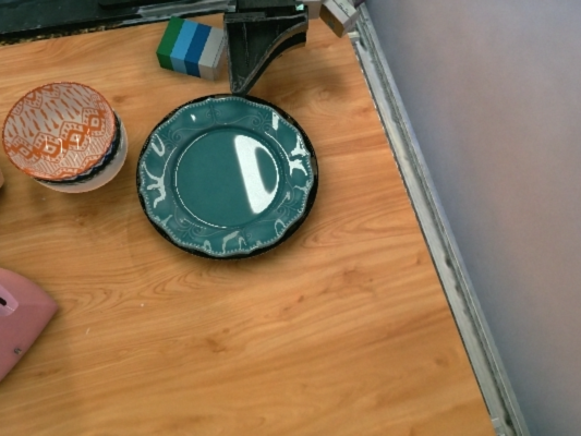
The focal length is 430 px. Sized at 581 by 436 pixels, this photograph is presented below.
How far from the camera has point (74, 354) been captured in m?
0.482

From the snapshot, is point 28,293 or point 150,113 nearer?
point 28,293

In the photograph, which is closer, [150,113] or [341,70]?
[150,113]

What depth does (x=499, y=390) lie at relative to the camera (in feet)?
1.812

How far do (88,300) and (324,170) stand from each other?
329 millimetres

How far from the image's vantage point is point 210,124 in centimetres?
54.5

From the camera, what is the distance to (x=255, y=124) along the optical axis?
0.548m

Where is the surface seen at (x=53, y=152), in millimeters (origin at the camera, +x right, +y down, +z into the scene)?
(-276, -77, 504)

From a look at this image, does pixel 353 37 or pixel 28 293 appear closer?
pixel 28 293

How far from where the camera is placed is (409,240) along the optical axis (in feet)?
1.808

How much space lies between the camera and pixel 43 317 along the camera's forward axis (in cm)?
47.6

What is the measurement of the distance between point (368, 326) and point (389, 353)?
0.129 feet

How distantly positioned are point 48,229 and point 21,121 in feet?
0.420

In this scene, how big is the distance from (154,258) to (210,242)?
8.1cm

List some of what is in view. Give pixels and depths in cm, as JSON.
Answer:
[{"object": "bowl", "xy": [103, 168], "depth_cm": 47.6}, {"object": "dark teal plate", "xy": [213, 150], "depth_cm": 54.4}]

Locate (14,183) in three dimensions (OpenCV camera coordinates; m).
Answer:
(-0.342, -0.043, 0.536)

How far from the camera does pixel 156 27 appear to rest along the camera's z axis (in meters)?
0.620

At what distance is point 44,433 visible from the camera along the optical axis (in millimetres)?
457
